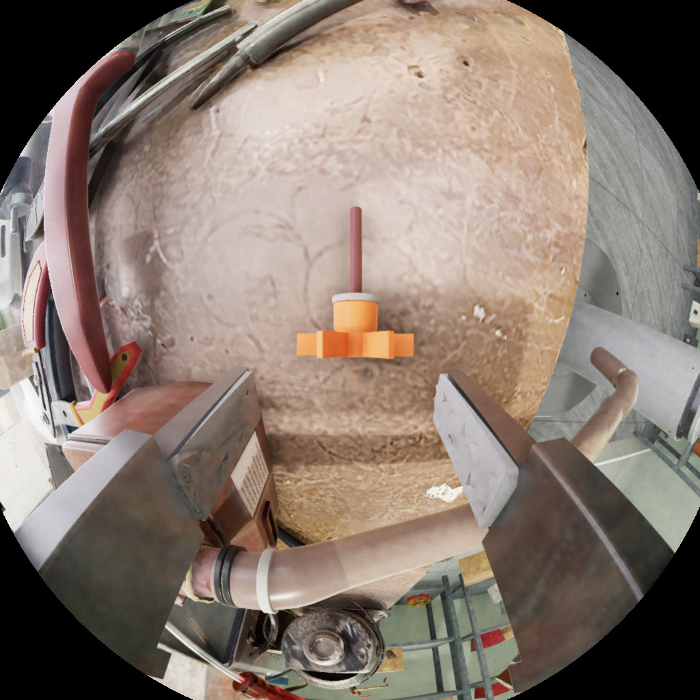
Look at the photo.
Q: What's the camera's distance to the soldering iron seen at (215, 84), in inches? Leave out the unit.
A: 2.1
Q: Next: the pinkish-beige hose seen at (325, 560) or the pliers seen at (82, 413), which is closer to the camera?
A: pinkish-beige hose
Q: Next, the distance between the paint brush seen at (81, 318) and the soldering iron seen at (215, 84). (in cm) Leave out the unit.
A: 10.3
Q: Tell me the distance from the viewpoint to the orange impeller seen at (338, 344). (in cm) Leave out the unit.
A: 6.6
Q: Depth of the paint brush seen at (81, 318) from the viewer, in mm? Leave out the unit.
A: 63
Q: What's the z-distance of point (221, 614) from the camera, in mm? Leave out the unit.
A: 132
